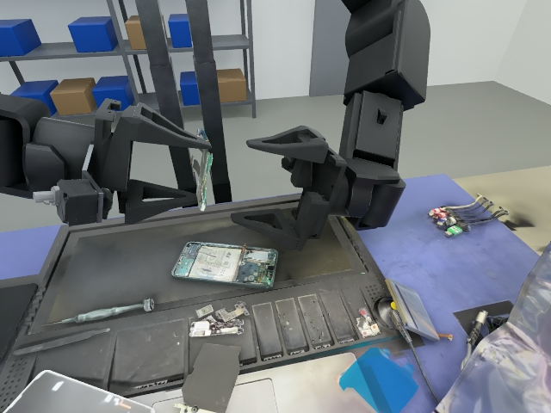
| the green main circuit board near (202, 190) to the spot at pixel (424, 95) straight line | 364mm |
| the spot at pixel (26, 138) to the dark grey sheet near (219, 378) straight line | 283mm |
| the black suction cup near (392, 316) depth (from camera) | 367mm |
